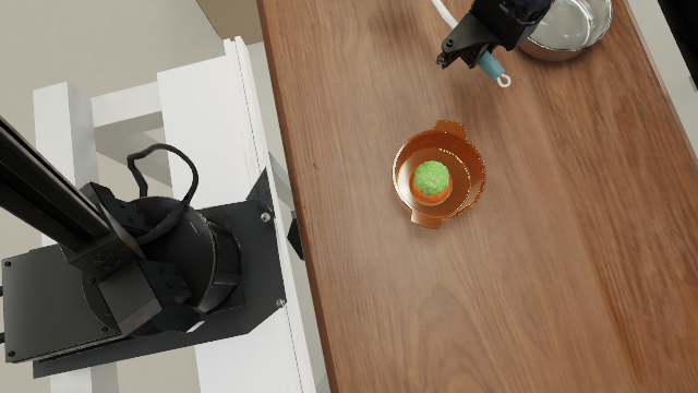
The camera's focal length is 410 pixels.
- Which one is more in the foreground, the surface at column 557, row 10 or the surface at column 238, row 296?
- The surface at column 238, row 296
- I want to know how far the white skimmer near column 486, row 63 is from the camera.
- 36.8 centimetres
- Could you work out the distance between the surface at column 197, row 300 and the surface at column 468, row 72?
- 34.1 centimetres
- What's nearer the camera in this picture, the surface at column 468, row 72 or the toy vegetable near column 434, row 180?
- The toy vegetable near column 434, row 180
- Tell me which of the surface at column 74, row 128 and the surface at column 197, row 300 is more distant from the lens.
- The surface at column 74, row 128
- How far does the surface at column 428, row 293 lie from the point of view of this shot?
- 38.4 centimetres
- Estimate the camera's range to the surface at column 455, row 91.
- 42.6 centimetres
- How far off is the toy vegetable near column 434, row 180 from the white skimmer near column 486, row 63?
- 11.8 centimetres
